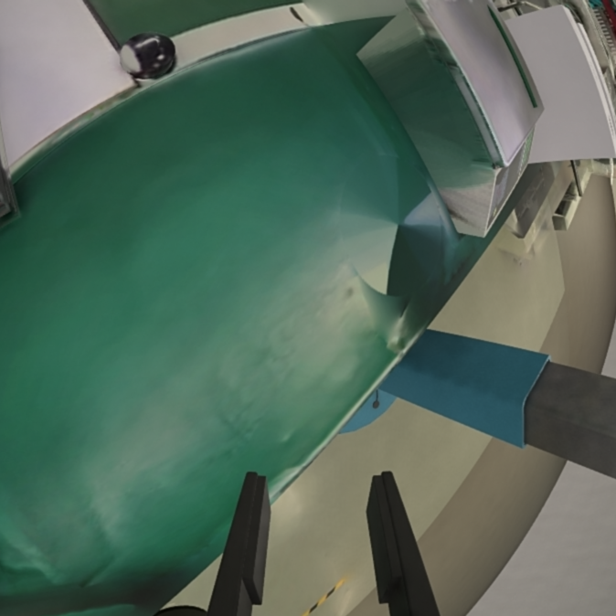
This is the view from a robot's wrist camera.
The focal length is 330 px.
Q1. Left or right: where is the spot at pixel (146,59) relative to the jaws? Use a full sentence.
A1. For alignment with the spot at pixel (146,59), the direction of travel is left.

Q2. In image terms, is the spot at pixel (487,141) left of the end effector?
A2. No

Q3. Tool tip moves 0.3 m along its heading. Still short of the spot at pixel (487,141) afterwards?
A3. No

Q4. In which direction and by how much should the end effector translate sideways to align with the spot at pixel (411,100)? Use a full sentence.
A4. The off-center distance of the spot at pixel (411,100) from the gripper centerline is 0.113 m to the right.

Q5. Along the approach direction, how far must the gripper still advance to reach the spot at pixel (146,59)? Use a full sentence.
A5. The remaining forward travel before the fingers are even with the spot at pixel (146,59) is 0.172 m.

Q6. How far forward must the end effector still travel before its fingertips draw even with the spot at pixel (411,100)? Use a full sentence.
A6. The remaining forward travel before the fingers are even with the spot at pixel (411,100) is 0.305 m.

